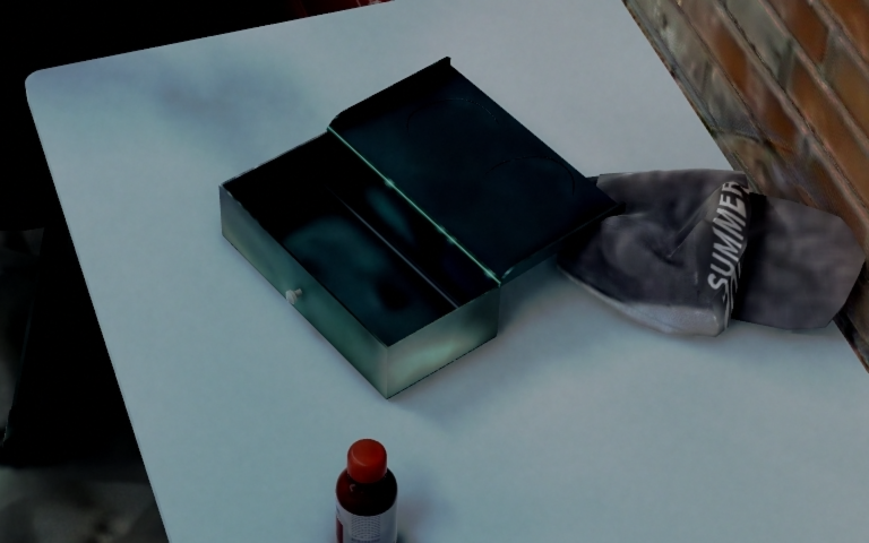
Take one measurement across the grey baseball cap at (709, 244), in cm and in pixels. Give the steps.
Physical span ~ 14.3 cm
Edge pixels: (705, 335), (714, 168)
Span in the image = sqrt((714 - 705)**2 + (335 - 168)**2) = 167 px
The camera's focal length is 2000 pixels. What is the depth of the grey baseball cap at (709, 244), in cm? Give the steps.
Distance = focal length * physical span / span in the image = 2000 * 14.3 / 167 = 171.3 cm
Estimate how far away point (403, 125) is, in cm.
179.3
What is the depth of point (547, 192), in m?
1.73
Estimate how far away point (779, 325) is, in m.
1.71
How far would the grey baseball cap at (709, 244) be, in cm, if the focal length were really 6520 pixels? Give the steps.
Distance = focal length * physical span / span in the image = 6520 * 14.3 / 167 = 558.3 cm
